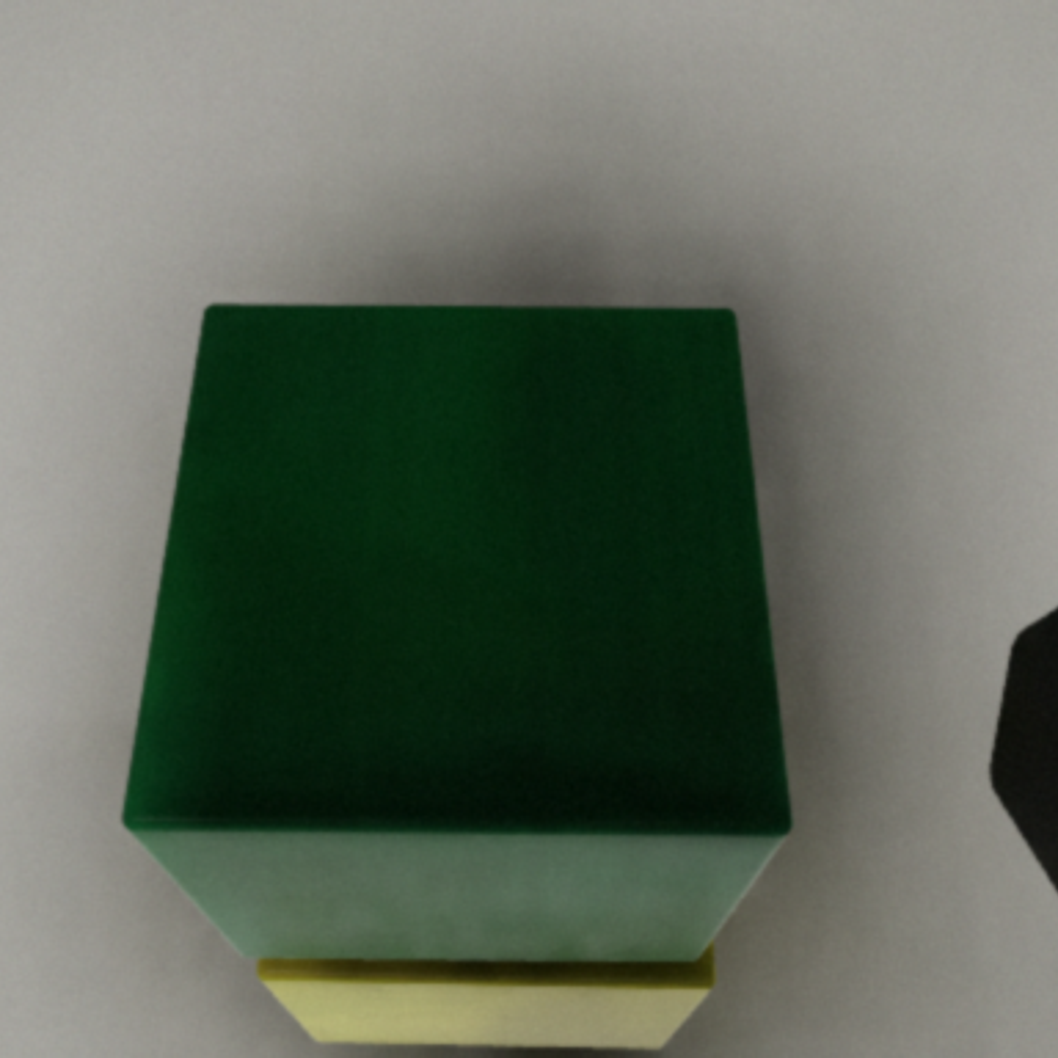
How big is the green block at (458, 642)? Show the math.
True size ≈ 6.4 cm
Opposite edges: (456, 958), (461, 306)
Size in pixels = √((461 − 456)² + (958 − 306)²) = 652 px
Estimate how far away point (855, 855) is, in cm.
19.1
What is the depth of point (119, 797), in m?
0.195
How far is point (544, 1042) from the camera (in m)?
0.173
